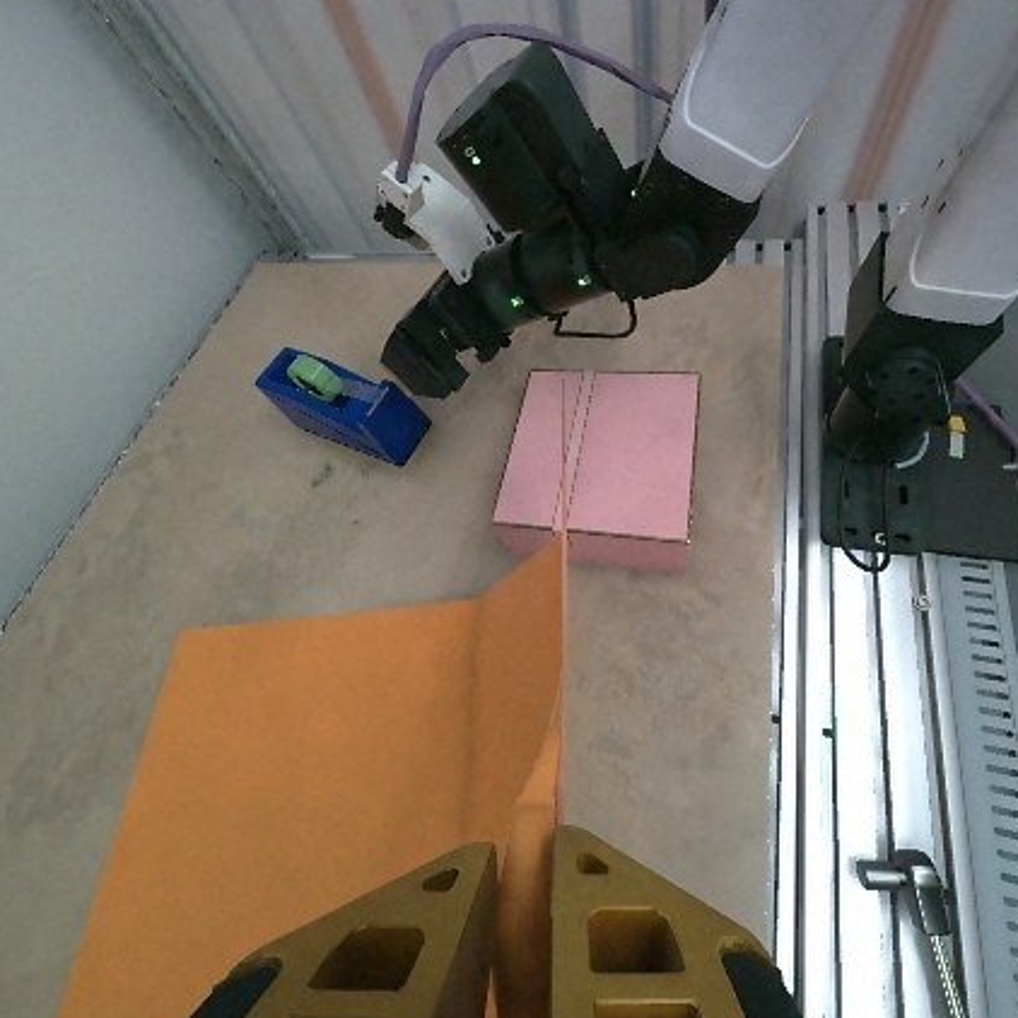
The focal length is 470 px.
the blue tape dispenser longest visible dimension - 162 mm
camera depth of the blue tape dispenser - 447 mm
